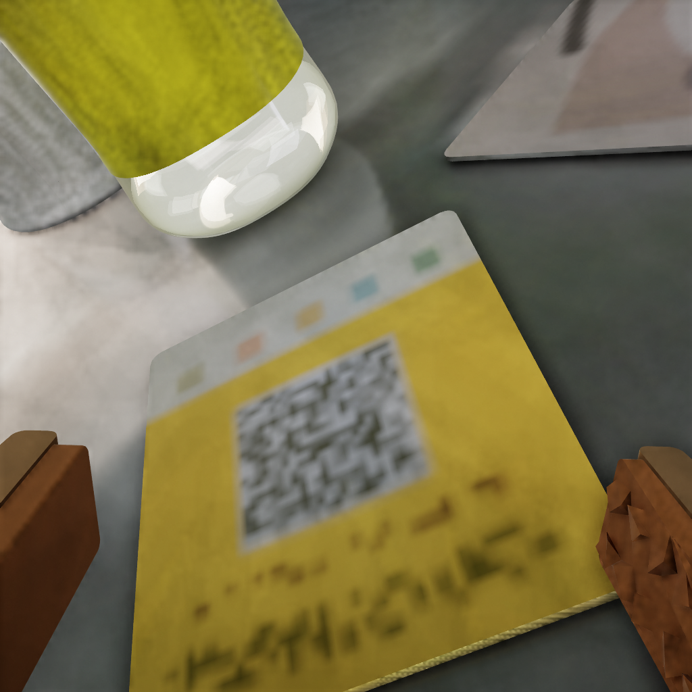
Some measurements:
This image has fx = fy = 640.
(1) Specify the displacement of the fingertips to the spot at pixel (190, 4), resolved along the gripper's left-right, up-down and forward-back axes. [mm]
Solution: left by 32 millimeters, up by 55 millimeters, forward by 93 millimeters
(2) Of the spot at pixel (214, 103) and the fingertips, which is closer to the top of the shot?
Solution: the spot at pixel (214, 103)
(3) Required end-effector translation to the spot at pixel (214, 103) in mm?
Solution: left by 29 millimeters, up by 36 millimeters, forward by 100 millimeters
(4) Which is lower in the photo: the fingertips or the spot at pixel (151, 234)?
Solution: the fingertips
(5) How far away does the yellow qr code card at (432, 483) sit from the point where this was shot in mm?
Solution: 99 millimeters
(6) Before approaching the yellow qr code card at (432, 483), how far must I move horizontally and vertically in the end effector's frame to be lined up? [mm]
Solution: right by 13 millimeters, down by 18 millimeters
